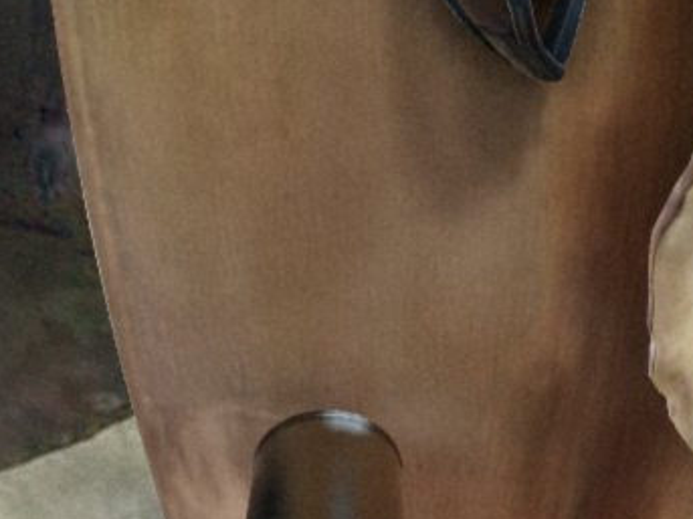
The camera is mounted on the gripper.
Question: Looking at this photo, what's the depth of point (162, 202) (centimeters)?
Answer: 18.0 centimeters

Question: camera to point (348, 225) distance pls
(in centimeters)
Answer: 18.3 centimeters

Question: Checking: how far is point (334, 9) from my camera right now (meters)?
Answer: 0.159 meters

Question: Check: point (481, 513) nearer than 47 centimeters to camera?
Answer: yes

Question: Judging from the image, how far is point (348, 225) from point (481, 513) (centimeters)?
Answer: 12.1 centimeters

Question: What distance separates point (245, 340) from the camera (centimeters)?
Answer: 19.9 centimeters

